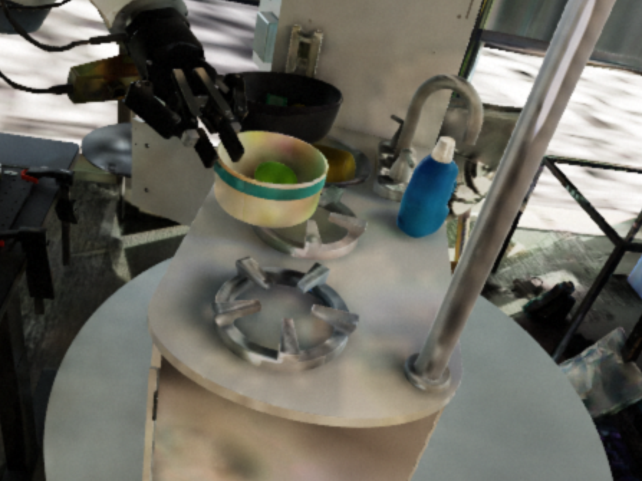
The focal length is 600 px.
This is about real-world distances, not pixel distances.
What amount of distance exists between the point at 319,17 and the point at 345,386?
58.1 centimetres

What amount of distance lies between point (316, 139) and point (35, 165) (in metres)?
0.765

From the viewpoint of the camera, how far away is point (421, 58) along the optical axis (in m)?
0.897

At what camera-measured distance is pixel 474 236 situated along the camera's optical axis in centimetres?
45.9

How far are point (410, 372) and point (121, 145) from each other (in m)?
2.114

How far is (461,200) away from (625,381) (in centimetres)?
85.6

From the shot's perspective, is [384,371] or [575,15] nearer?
[575,15]

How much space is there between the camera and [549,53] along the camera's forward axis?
38.0 cm

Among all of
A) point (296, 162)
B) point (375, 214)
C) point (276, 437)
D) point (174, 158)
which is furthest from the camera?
point (174, 158)

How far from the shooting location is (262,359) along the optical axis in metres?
0.519

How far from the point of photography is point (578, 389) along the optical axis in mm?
2196

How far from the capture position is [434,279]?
0.681m

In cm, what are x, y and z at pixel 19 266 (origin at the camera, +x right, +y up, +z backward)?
(-51.7, -4.4, -104.5)

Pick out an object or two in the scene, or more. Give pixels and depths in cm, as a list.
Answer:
- black bowl [305, 95]: 91.6 cm
- blue bottle [417, 223]: 72.2 cm

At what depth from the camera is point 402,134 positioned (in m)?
0.831

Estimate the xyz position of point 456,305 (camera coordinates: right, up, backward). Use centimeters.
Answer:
(11.1, -5.3, -49.1)

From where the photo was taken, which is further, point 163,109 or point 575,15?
point 163,109

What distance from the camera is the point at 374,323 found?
599 mm
